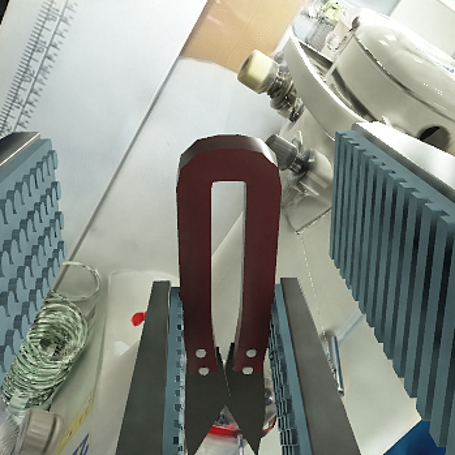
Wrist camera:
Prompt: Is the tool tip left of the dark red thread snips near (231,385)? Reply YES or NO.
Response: YES.

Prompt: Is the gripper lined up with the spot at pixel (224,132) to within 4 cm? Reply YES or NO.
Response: NO.

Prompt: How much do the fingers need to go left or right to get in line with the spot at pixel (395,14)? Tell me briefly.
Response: Best guess: 14.5 cm right.

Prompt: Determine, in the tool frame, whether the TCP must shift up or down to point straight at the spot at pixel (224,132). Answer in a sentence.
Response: Go down.

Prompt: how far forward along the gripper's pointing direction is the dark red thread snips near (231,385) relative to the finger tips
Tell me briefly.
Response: 5.5 cm or so.

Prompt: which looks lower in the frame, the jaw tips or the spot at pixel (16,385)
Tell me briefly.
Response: The spot at pixel (16,385) is lower in the frame.

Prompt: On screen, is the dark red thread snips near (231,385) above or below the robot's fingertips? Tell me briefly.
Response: In the picture, the dark red thread snips near (231,385) is below the robot's fingertips.

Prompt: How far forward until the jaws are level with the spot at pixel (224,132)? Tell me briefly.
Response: 40.5 cm in the pointing direction.

